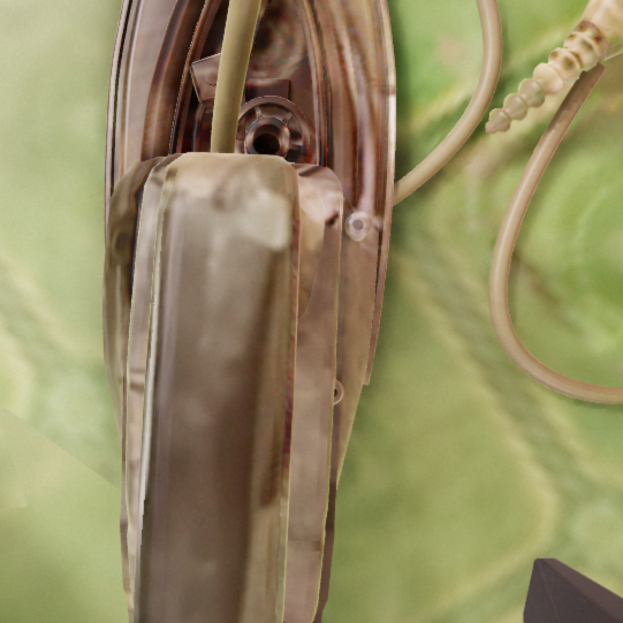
Ignoring sideways offset, the brown power cord at column 606, row 36 is ahead of the fingertips along the gripper's axis by 14.9 cm.
The lateral shift required before the jaws line up with the brown power cord at column 606, row 36 is 11.6 cm to the right.
To be in line with the spot at column 303, row 1, the fingertips should slide 1.8 cm to the right.
